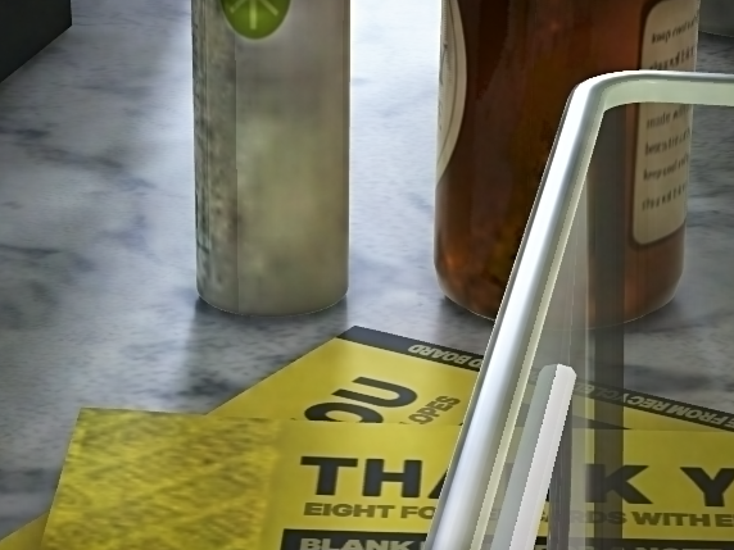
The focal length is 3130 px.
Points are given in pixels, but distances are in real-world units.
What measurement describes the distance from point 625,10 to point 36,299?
0.127 m

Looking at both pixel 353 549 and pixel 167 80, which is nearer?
pixel 353 549

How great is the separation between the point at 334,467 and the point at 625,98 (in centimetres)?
21.2

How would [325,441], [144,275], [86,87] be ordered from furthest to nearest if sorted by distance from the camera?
1. [86,87]
2. [144,275]
3. [325,441]

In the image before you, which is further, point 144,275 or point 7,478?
point 144,275

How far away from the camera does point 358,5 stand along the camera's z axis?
78.7 centimetres

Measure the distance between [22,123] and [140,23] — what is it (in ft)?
0.267

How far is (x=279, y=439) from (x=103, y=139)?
0.181 metres

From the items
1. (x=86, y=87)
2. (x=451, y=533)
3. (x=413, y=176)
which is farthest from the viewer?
(x=86, y=87)

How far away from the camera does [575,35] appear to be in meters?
0.559

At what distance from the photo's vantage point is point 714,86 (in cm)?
30.8

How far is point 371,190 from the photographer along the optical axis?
0.657 m

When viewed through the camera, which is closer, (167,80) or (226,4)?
(226,4)

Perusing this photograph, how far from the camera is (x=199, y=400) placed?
0.553m

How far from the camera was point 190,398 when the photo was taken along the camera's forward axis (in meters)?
0.554

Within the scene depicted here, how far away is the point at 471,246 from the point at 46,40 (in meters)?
0.198

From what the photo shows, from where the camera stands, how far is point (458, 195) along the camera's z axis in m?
0.581

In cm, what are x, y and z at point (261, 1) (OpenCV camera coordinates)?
(-1.9, -4.9, 56.5)

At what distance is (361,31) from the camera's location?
766 millimetres

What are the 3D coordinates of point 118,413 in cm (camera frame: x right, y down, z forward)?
(-4.2, 2.3, 52.8)

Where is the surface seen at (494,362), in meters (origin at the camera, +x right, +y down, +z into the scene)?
(0.010, 0.007, 0.240)

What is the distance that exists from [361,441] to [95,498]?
0.049 metres

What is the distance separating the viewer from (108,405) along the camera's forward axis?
0.551m
